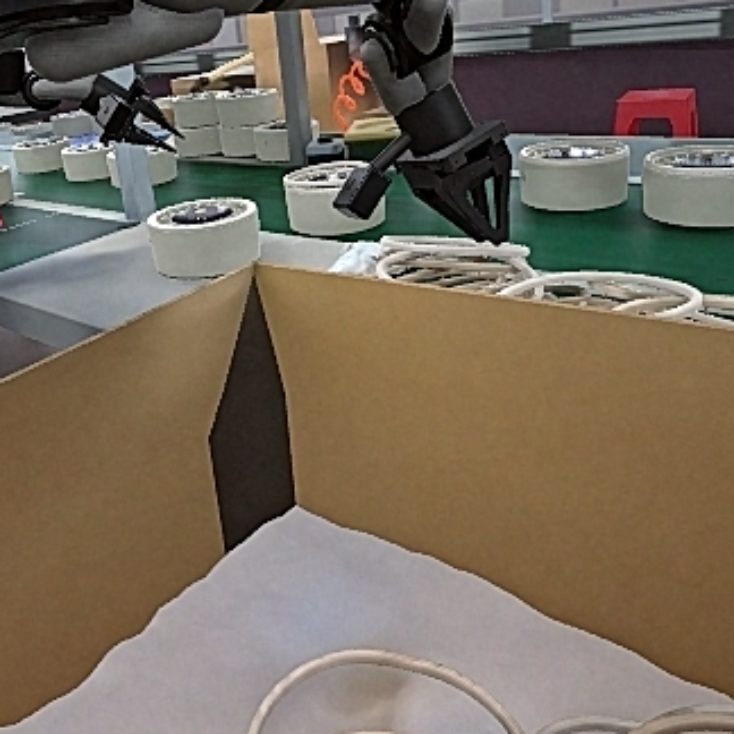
Which one is deeper in the image, the spot at pixel (318, 277) or the spot at pixel (245, 166)?
spot at pixel (245, 166)
Which sits closer to the camera, the spot at pixel (707, 655) or the spot at pixel (259, 159), in this frame?
spot at pixel (707, 655)
Tell me how far into the scene the spot at pixel (465, 653) sits, measured from the camera. Measure in inches. Digits only.
21.4
What's the camera depth reading for the spot at pixel (277, 662) (inches)? Digits only.
20.7
Depth reading at the spot at pixel (331, 483) (inches)? Digits only.
25.7
From the spot at pixel (707, 655), how far is the spot at pixel (318, 277) (inches)? Digits only.
12.7
Tell me the distance between the spot at pixel (245, 166) and the spot at pixel (259, 159). Measure in inches. Digits only.
1.5
